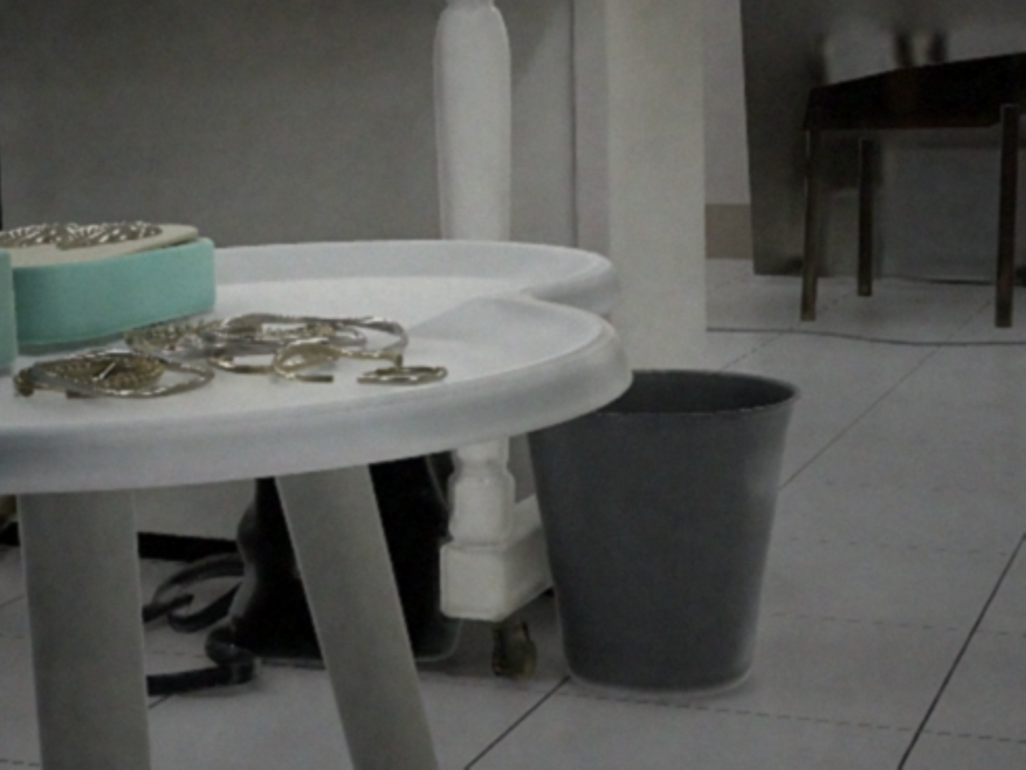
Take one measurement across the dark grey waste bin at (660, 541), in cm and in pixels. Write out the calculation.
True size ≈ 19.3 cm
Edges: (538, 509), (769, 549)
Size in pixels = √((769 - 538)² + (549 - 509)²) = 234 px
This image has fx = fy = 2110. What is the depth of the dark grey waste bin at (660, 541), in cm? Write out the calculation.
Distance from the camera = focal length × true size / size in pixels = 2110 × 19.3 / 234 = 174.0 cm
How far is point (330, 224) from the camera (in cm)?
211.4
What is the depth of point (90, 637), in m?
0.459
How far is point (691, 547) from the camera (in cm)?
170.4
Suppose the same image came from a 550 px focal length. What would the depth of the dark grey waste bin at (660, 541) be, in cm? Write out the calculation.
Distance from the camera = focal length × true size / size in pixels = 550 × 19.3 / 234 = 45.4 cm
